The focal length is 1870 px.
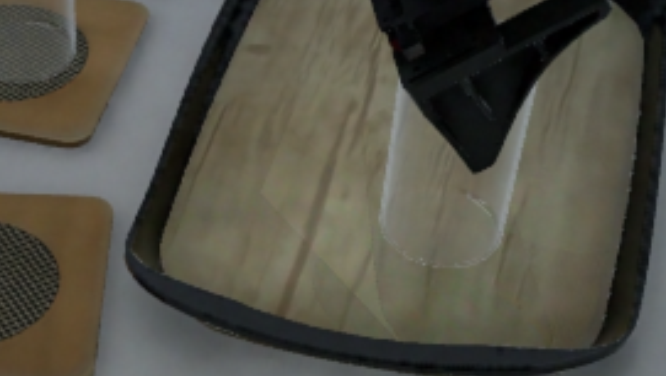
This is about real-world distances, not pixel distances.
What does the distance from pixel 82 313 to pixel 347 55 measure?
0.282 meters

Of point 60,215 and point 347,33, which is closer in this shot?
point 60,215

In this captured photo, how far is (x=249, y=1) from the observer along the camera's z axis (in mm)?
1228

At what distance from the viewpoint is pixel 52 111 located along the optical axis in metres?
1.137

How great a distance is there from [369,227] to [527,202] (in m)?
0.097

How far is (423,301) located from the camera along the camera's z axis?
3.384 ft

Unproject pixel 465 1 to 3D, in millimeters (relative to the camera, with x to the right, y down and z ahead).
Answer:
(61, -85, 856)

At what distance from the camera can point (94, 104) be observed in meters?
1.145

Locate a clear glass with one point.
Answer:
(33, 30)

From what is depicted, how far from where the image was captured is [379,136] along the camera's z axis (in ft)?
3.733

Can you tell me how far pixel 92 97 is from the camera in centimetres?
115.0

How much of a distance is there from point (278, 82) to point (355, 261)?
0.550ft

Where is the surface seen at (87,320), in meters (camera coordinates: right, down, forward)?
(-0.132, 0.071, 1.005)

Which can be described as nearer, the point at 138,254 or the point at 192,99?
the point at 138,254

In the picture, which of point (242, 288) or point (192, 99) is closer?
point (242, 288)

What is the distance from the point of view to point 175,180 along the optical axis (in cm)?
109.1

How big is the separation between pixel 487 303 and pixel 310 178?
141 millimetres

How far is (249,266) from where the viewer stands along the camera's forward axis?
1.045 meters
